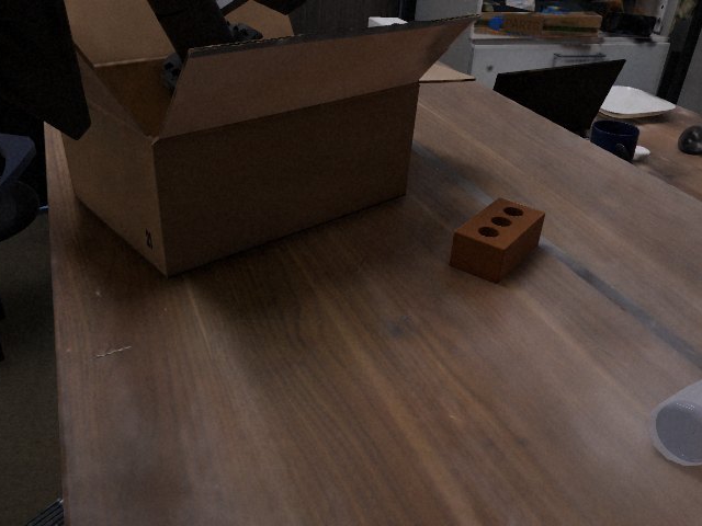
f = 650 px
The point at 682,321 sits 580 mm from the camera.
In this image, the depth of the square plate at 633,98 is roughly 1727 mm.
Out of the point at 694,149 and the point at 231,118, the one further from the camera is the point at 694,149.
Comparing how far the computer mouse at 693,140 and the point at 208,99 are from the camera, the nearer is the point at 208,99.
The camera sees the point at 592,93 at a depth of 1387 mm.
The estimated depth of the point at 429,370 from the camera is 504 mm.
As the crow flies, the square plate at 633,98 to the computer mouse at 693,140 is 359 mm.
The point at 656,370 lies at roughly 519 mm from the camera.
